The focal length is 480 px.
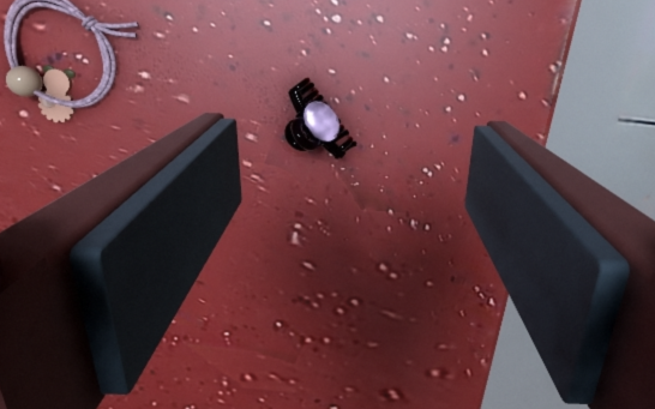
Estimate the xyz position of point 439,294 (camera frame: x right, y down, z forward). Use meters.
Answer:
(0.065, 0.052, 0.274)

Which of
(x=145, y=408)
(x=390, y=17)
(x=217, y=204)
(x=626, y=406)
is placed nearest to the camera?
(x=626, y=406)

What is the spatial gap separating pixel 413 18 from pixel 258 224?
13.4 cm

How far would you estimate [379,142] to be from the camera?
0.817ft

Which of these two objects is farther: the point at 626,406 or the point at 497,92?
the point at 497,92

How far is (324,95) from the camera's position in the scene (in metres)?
0.243

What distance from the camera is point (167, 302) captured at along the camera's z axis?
6.9 cm

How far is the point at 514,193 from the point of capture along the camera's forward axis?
7.5 cm

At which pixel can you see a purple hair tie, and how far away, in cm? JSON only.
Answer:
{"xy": [52, 102], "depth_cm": 24.4}

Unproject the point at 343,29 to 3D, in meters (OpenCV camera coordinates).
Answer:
(0.008, -0.086, 0.233)

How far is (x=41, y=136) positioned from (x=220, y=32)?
109mm

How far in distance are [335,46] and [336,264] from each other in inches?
4.62

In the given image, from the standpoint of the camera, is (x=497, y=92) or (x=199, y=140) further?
(x=497, y=92)

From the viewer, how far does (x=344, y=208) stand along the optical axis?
10.27 inches

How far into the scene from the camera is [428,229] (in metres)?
0.262

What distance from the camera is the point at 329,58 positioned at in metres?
0.238

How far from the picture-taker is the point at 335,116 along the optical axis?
0.233 meters

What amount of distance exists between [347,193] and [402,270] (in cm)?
5.5
